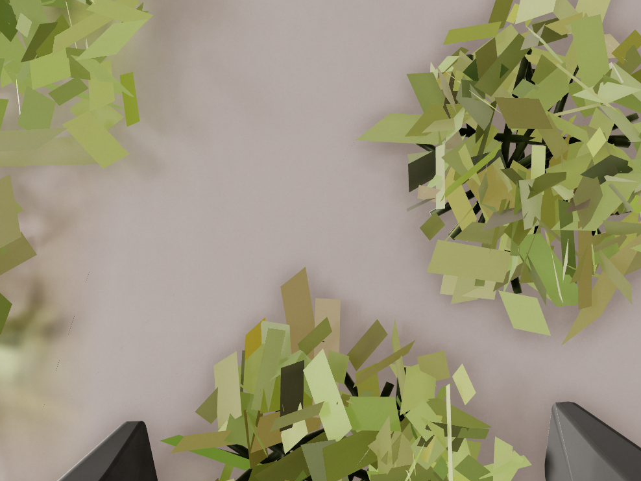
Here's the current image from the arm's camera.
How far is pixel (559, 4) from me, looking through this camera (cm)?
11.6 centimeters
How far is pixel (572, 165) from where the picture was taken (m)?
0.109 meters
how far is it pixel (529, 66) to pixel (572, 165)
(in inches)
0.8 inches
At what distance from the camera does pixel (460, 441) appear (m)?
0.105 meters
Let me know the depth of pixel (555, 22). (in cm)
11.4 centimeters
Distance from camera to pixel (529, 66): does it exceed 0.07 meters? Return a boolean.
True
